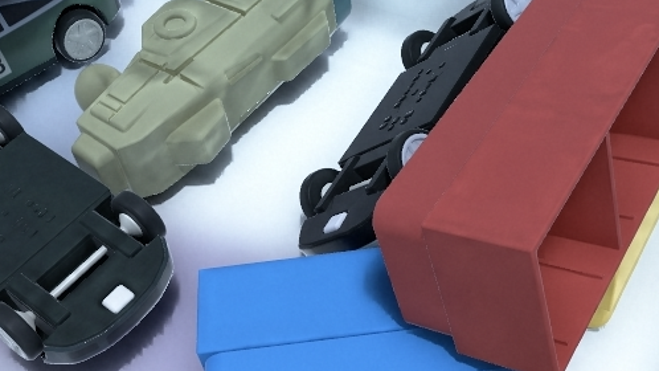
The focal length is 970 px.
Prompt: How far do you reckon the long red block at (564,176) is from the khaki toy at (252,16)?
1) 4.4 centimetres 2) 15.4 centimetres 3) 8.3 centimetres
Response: 3

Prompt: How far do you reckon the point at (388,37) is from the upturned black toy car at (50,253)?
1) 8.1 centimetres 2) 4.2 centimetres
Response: 1

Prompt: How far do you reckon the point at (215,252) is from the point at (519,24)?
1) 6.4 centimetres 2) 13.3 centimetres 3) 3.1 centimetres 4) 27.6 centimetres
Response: 1

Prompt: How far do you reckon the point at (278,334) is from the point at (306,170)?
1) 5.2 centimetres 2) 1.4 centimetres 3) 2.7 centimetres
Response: 1

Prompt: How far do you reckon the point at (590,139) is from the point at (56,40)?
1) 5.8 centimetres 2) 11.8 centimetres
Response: 2

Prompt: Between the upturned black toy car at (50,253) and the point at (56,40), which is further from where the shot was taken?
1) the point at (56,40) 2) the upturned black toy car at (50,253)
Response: 1

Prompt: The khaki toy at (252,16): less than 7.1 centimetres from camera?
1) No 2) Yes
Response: 1

